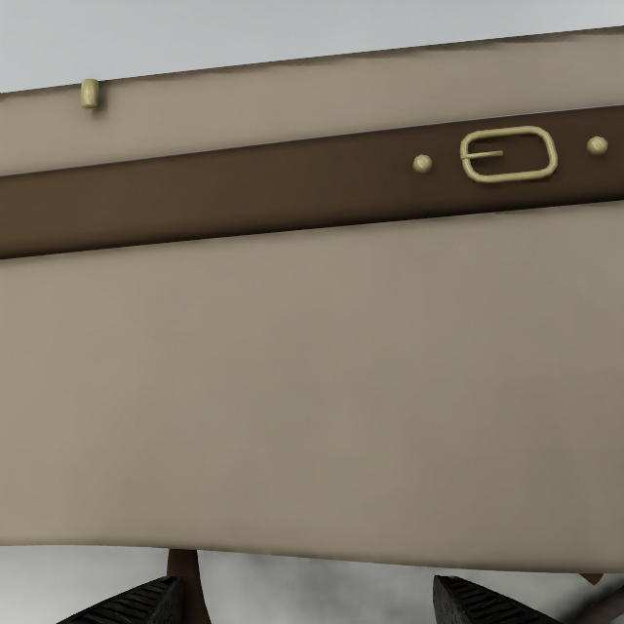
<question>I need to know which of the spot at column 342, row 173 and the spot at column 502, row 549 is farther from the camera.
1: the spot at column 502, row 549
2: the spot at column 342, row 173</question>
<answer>2</answer>
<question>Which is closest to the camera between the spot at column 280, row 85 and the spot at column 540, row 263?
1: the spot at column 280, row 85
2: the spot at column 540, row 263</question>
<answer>2</answer>
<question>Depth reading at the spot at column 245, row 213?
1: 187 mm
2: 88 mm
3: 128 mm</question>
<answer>1</answer>
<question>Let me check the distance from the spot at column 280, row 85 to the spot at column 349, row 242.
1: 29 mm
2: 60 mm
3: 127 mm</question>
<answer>2</answer>
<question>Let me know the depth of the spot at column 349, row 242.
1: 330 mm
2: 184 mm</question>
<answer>2</answer>
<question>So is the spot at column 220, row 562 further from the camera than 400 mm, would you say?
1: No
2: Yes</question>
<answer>1</answer>
